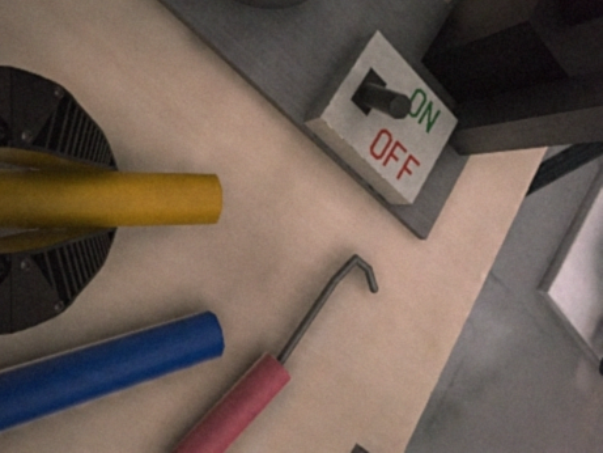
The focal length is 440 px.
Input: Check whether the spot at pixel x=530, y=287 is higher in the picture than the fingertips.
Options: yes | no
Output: no
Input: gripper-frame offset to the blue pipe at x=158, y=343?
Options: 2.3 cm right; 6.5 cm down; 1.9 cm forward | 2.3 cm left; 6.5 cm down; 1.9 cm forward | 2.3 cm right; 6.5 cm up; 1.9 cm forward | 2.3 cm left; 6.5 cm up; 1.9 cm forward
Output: 2.3 cm right; 6.5 cm down; 1.9 cm forward
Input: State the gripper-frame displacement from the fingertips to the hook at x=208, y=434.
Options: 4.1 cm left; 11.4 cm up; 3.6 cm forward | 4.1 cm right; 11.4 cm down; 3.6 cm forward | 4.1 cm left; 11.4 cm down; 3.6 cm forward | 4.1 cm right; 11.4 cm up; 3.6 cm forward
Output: 4.1 cm right; 11.4 cm down; 3.6 cm forward
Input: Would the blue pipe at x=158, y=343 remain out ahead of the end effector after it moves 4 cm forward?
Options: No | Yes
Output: No
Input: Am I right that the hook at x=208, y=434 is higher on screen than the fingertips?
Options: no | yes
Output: no
